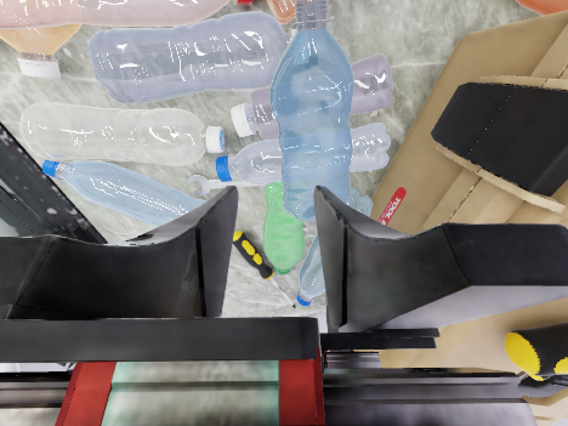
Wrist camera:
proximity winner the spot at (537, 18) vs the spot at (219, 288): spot at (219, 288)
nearest to cam (the blue plastic bottle @ (317, 77)|the spot at (488, 7)): blue plastic bottle @ (317, 77)
the blue plastic bottle @ (317, 77) distance from the spot at (537, 18) (cm): 16.3
the spot at (504, 329) camera distance (cm): 18.1
the spot at (517, 405) depth (from camera) (cm): 3.3
the spot at (242, 231) depth value (cm): 40.2
the spot at (509, 33) camera range (cm): 19.4
